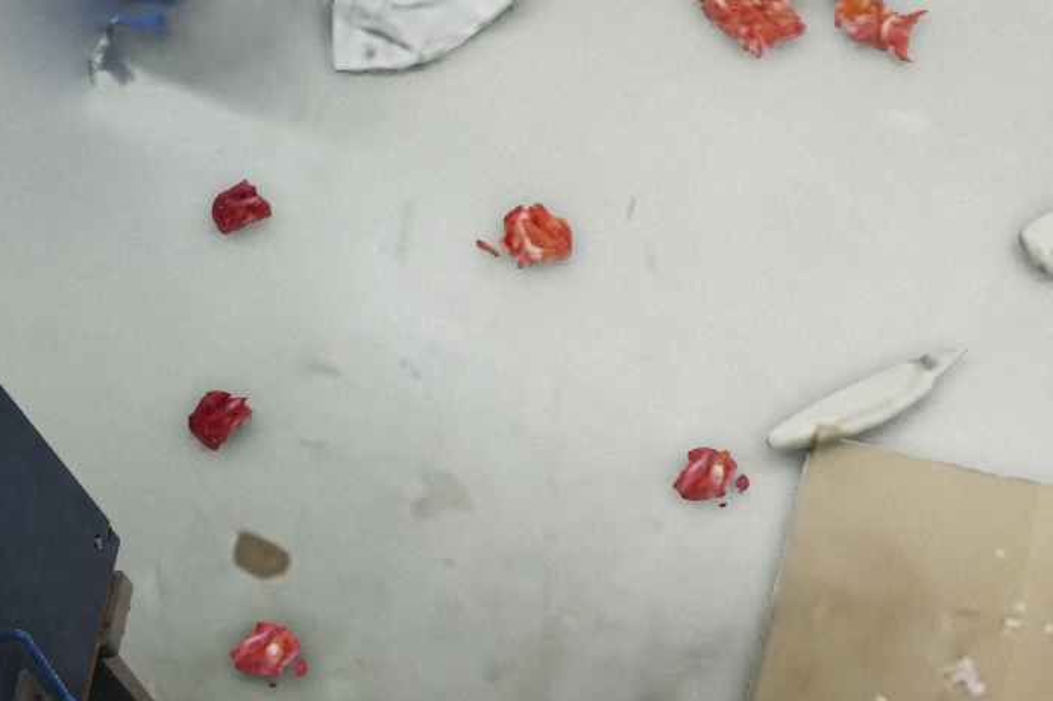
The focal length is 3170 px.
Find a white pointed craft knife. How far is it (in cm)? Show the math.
Pixel: (912, 384)
Endpoints: (859, 381), (880, 424)
Span in pixels = √((880 - 859)² + (424 - 381)²) = 48 px
True span ≈ 1.7 cm
Depth = focal length × true span / span in pixels = 3170 × 1.7 / 48 = 112.3 cm
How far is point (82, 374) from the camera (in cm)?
111.8
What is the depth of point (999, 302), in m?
1.14
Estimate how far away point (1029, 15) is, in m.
1.20
